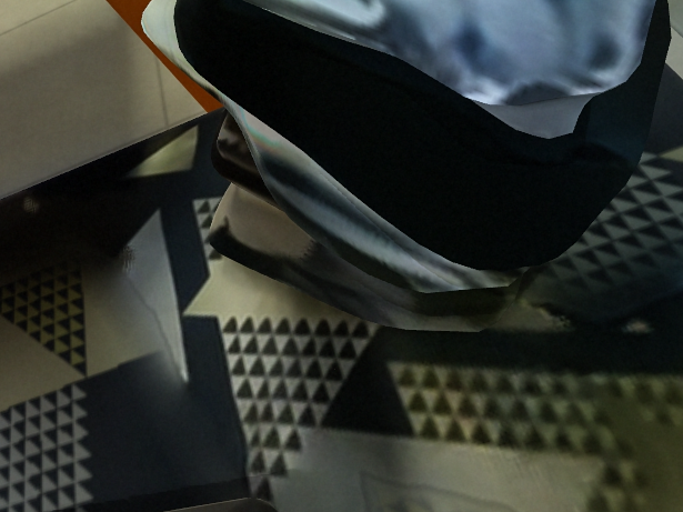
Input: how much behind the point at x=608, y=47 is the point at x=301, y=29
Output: about 4.4 cm
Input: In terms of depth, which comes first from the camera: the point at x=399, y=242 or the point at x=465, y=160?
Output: the point at x=465, y=160
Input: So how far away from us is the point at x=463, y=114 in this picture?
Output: about 12.8 cm
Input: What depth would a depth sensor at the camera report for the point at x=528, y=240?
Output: about 13.2 cm
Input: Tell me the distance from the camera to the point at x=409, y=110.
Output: about 12.7 cm
